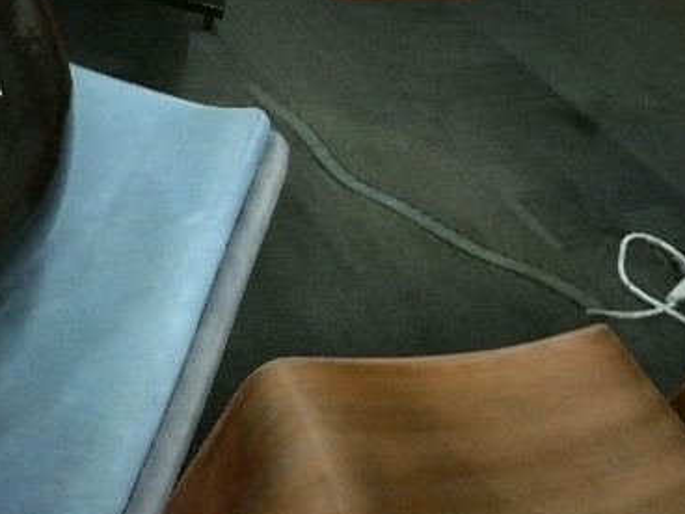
- What depth would a depth sensor at the camera report for the spot at (671, 332)? I need it in meters. Roughly is fine.
- The camera is 1.6 m from the spot at (671, 332).
- Looking at this photo, is the spot at (274, 41) farther from the camera than the spot at (211, 274)? (yes/no)
- Yes
- So how far is the spot at (630, 311) from the spot at (389, 62)? I need it in meters. Roughly is fine.
- approx 0.9 m
